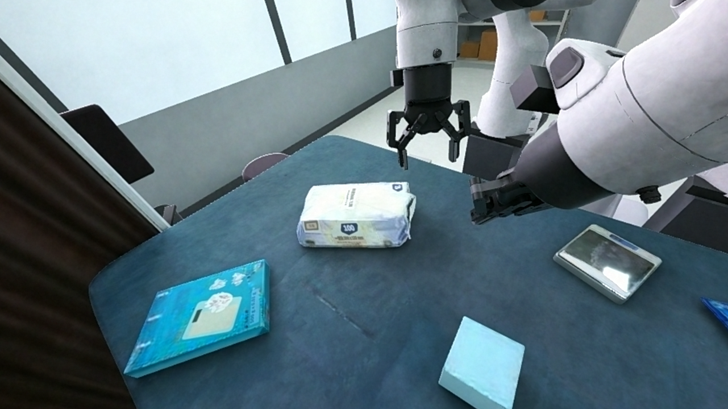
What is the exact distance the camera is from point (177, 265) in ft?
1.74

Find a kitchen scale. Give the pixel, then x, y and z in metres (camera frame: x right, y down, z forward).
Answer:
(632, 266), at (0.429, 0.100, 0.367)

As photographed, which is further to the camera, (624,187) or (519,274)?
(519,274)

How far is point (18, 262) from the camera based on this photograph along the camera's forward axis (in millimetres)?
471

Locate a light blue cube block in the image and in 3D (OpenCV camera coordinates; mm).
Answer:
(482,378), at (129, 189, 254)

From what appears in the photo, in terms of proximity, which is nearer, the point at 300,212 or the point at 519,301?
the point at 519,301

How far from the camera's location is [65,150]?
0.47 metres

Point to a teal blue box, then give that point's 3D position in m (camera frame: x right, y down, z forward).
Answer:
(234, 311), at (-0.204, 0.173, 0.404)

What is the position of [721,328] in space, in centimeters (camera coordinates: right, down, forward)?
(48.8, 17.1, 30.3)

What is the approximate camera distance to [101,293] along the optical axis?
502mm

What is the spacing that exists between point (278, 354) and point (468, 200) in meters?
0.47

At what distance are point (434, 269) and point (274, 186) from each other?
0.48 metres

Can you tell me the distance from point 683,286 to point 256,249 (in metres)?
0.74

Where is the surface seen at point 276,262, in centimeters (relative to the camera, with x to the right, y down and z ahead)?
(-17.0, 11.8, 49.7)

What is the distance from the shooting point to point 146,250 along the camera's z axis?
57.4 centimetres

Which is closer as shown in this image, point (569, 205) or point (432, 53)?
point (569, 205)

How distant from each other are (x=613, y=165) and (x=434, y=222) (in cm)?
36.9

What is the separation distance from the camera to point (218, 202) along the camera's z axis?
67.4cm

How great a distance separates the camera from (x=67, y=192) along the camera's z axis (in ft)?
1.61

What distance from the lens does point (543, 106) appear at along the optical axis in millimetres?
220
